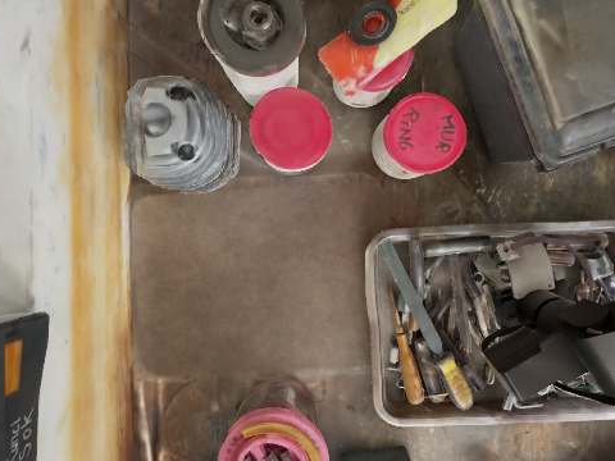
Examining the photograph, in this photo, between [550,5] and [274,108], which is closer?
[550,5]

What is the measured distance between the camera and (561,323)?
46.0cm

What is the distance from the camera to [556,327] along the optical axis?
18.95 inches

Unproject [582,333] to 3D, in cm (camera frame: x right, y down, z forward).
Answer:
(25.9, 9.7, 42.1)

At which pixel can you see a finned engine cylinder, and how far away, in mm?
(185, 155), 534 mm

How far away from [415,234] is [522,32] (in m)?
0.289

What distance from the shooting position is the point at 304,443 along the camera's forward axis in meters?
0.577

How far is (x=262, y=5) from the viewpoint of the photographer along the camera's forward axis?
0.433m

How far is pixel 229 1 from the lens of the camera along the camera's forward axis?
0.460 meters

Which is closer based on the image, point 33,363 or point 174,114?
point 33,363

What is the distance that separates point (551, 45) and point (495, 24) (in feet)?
0.218

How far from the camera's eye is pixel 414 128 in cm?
58.5

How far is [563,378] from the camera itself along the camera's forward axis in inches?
18.24

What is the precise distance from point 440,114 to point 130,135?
0.391 metres

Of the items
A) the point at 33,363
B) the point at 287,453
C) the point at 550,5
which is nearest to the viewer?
the point at 33,363

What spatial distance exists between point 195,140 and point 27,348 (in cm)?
26.7

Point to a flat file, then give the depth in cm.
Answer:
(458,387), 64.7 cm

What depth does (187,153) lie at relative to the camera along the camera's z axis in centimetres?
53.4

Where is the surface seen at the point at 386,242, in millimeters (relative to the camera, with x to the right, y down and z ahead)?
(115, 18, 652)

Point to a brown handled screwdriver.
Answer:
(410, 369)
